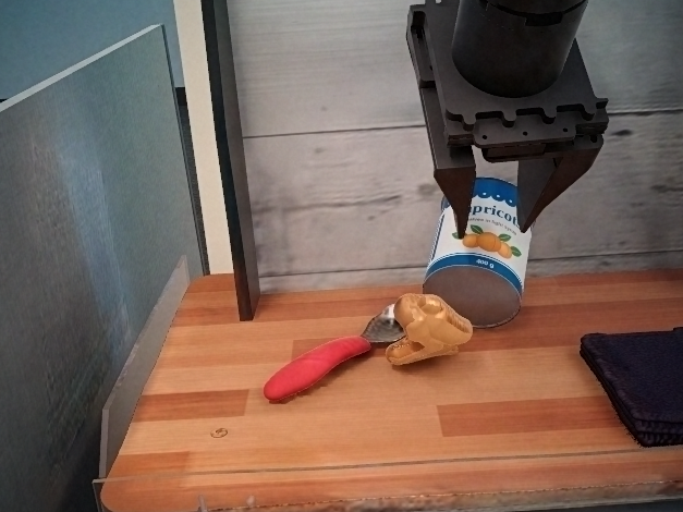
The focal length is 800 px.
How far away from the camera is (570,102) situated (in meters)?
0.390

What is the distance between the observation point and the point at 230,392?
46.8 centimetres

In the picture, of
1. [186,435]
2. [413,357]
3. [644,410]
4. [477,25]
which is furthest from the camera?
[413,357]

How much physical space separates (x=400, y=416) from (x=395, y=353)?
0.044 metres

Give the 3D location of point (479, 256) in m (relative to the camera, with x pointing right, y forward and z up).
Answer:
(0.084, 0.483, 0.000)

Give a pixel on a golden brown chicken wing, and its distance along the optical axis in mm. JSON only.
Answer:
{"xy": [423, 332], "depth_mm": 438}

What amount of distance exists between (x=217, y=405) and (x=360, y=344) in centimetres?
9.4

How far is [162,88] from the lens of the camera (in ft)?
3.061

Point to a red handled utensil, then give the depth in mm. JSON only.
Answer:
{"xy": [328, 354], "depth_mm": 472}

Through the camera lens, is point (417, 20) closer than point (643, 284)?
Yes

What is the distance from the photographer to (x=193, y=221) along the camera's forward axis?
1.047 metres

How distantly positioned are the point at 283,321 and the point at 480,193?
0.160 metres

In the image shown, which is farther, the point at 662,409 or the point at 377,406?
the point at 377,406

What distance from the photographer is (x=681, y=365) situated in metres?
0.440

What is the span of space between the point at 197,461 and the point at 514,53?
253mm

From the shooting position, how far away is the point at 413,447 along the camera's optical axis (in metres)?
0.406

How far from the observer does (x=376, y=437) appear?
41.6 cm

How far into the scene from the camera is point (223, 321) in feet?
1.829

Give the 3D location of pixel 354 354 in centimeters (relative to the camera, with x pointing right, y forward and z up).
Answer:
(0.8, 48.3, -6.0)
